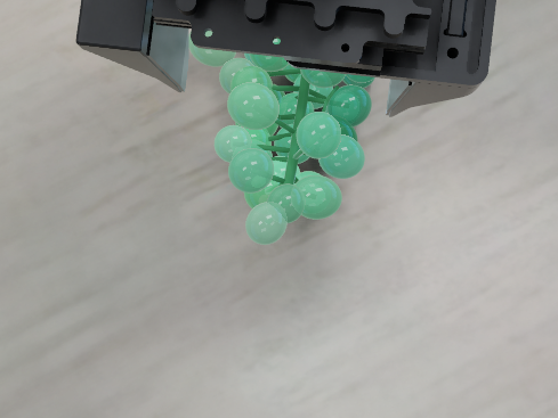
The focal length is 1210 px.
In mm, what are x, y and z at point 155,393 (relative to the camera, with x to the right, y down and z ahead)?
(-45, 68, 443)

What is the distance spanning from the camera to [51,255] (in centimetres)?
46.6

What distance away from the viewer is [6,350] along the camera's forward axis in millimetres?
450

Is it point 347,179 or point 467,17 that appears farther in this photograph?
point 347,179

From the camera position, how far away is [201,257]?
1.530ft

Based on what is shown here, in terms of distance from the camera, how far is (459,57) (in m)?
0.359

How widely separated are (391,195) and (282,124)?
52 mm

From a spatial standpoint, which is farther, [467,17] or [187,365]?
[187,365]

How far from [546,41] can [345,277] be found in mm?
138

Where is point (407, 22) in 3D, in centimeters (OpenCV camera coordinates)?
(3.7, -5.4, 34.9)

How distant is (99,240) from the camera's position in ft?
1.539

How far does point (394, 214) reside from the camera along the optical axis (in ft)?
1.558

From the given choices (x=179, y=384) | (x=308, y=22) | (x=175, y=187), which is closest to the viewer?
(x=308, y=22)

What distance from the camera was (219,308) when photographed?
1.502 ft

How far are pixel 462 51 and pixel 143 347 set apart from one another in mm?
171

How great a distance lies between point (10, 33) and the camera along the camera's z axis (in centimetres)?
50.9

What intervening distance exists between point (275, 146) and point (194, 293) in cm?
6.5

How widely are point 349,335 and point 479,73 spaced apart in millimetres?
133

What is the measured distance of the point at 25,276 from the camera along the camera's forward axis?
46.3cm

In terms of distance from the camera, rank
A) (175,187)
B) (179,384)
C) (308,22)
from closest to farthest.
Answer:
(308,22), (179,384), (175,187)

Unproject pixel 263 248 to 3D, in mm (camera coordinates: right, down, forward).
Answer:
(-6, 15, 468)

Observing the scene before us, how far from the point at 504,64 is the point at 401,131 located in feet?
0.180

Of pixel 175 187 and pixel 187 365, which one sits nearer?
pixel 187 365
